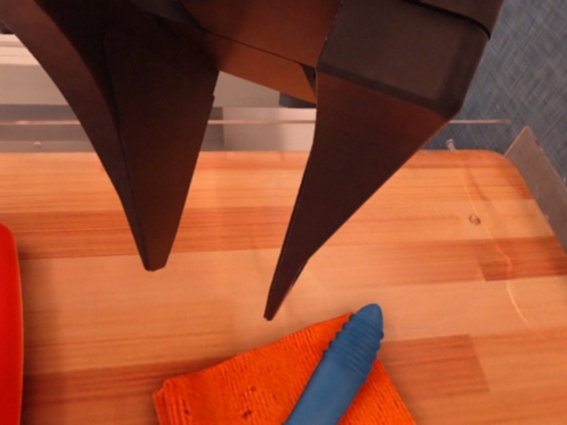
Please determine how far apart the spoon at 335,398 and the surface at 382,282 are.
7.6 centimetres.
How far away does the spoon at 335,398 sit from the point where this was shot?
18.2 centimetres.
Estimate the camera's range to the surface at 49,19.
8.2 centimetres.
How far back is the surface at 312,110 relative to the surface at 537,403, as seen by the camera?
61.6 centimetres.
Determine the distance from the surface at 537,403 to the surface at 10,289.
25.5 centimetres.
